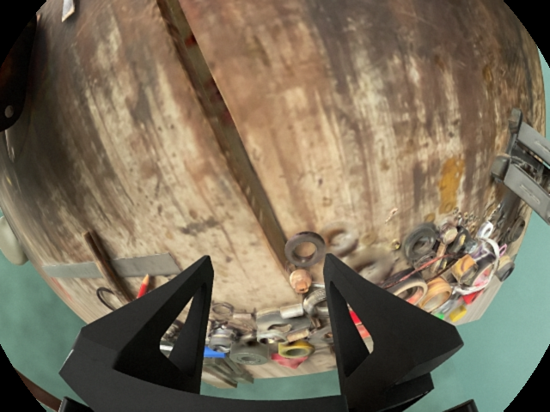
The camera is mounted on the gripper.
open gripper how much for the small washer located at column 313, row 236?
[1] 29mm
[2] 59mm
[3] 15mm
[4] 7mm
1
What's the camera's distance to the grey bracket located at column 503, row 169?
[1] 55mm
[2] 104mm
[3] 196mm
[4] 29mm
2
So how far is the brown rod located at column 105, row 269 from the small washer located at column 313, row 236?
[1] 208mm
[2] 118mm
1
